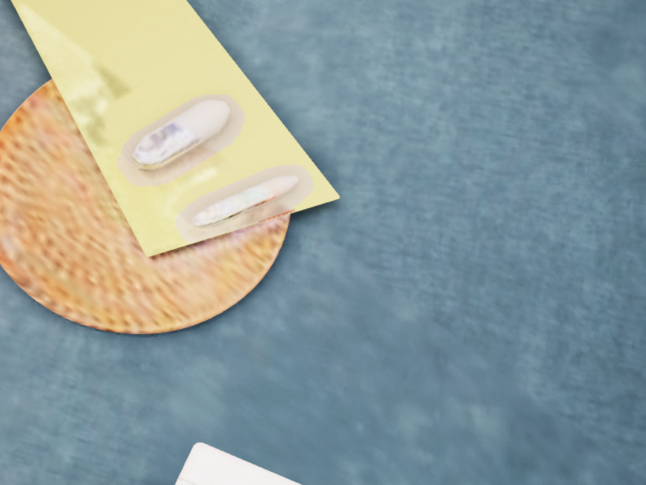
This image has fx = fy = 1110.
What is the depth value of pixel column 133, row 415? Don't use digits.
Five hundred twenty-eight millimetres.
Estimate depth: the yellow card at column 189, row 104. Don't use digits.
Five hundred eighty-three millimetres.
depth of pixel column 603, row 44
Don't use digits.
Six hundred thirty-seven millimetres.
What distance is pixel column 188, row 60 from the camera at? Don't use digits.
Five hundred ninety-four millimetres.
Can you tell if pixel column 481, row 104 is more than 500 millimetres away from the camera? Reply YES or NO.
YES.
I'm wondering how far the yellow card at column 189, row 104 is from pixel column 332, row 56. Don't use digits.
Eighty-eight millimetres.
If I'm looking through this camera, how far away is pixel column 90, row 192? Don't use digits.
Five hundred sixty-three millimetres.
